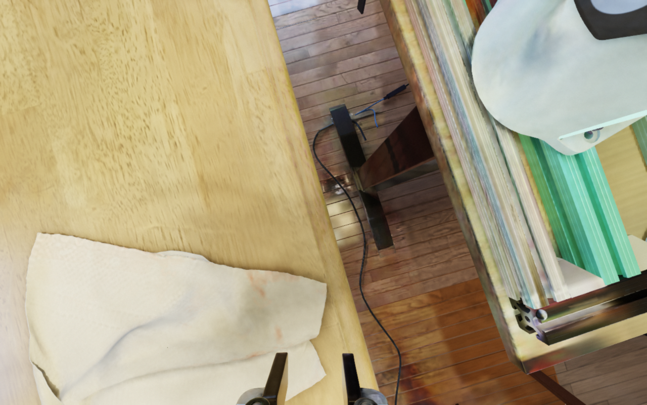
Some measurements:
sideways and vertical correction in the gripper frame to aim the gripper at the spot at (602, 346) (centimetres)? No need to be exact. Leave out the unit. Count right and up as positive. +32, -6
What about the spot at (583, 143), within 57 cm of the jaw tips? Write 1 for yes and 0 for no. 1
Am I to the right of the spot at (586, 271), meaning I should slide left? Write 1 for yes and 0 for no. 0
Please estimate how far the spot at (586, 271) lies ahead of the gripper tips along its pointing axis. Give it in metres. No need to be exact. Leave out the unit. 0.09
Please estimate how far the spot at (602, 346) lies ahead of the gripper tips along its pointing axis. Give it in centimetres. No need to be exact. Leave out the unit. 12
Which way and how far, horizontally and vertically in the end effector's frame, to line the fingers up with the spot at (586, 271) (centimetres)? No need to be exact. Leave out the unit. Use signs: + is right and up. +26, +3
